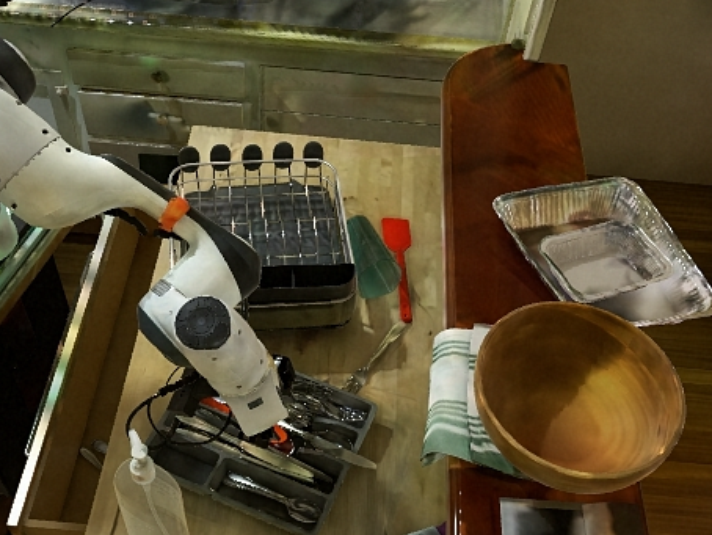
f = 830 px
Determine whether pixel x=115, y=98 or the wooden bowl at x=573, y=391 is closer to the camera.
the wooden bowl at x=573, y=391
Tell me which of pixel x=537, y=532 and pixel x=110, y=360 is more distant from the lens.
pixel x=110, y=360
Could you estimate how far the gray dish rack at x=278, y=211 is from the camera? Round it.
1.6 m
Pixel x=184, y=361 vs pixel x=33, y=490: is the first one nearer the camera? (yes/no)
yes
Let me check the distance from the wooden bowl at x=573, y=391 to the red spatula at x=395, y=240. Round it.
0.5 m
i need the depth for the red spatula at x=395, y=240
Round it.
1.6 m
